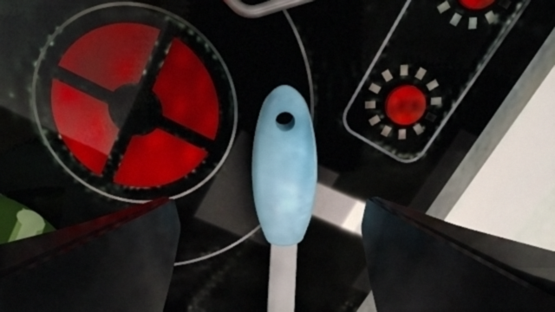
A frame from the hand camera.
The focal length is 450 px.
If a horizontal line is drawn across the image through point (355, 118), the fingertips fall below it.
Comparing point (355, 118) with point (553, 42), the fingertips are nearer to point (355, 118).
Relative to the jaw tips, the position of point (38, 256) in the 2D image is lower.
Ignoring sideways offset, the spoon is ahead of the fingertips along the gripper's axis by 1.4 centimeters.
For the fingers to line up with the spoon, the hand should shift 0.3 centimeters to the right.
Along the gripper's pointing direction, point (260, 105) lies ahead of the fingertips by 3.9 centimeters.
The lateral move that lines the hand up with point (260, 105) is 0.3 centimeters to the left.
